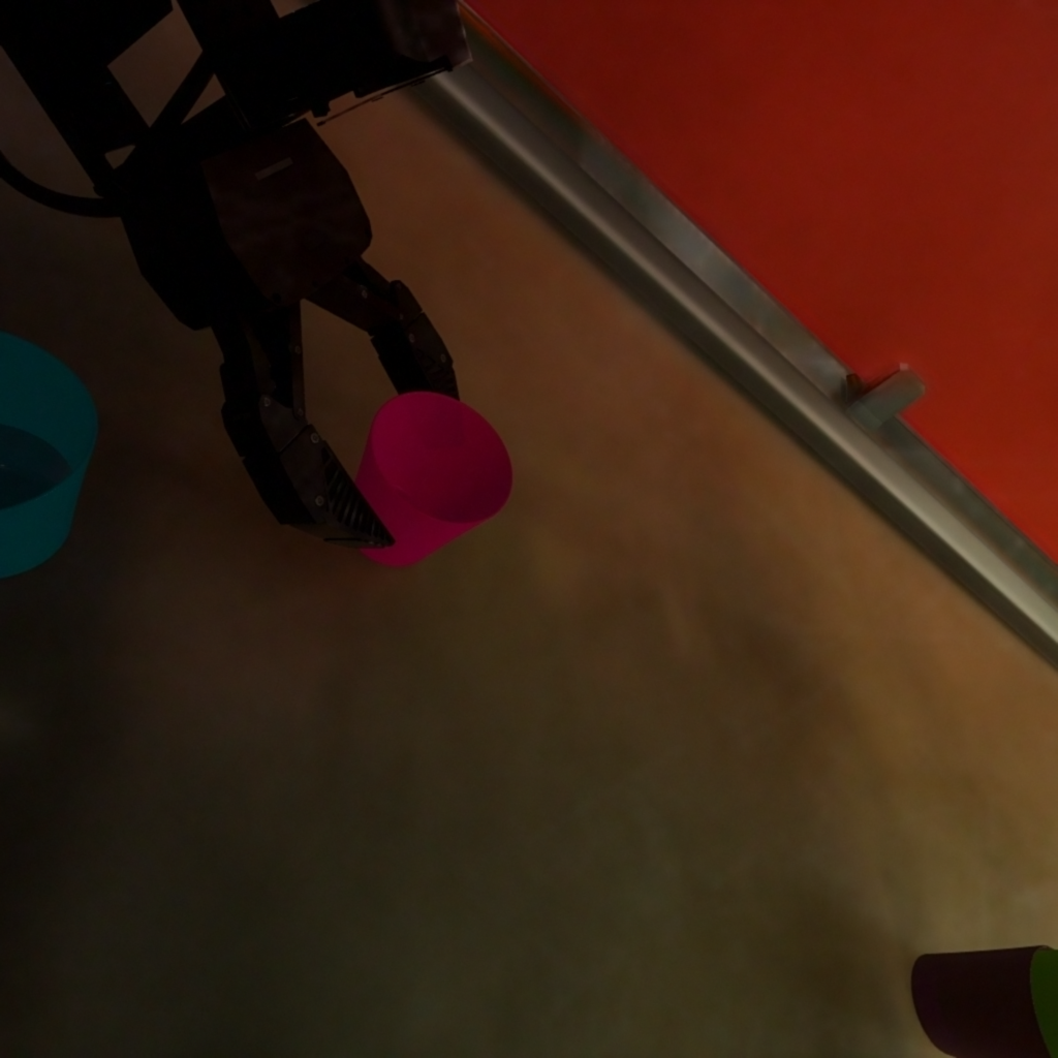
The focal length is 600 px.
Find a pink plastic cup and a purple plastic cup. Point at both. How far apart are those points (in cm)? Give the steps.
Pink plastic cup: at (418, 498), depth ≈ 38.7 cm
Purple plastic cup: at (959, 1005), depth ≈ 39.7 cm
Difference in the image plane ≈ 49.1 cm
Depth difference = 39.7 − 38.7 = 1.0 cm
Total distance = √(difference in the image plane² + depth difference²) = √(49.1² + 1.0²) = 49.1 cm
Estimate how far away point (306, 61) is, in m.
0.189
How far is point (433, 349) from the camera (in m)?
0.339
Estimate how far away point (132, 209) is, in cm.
22.8
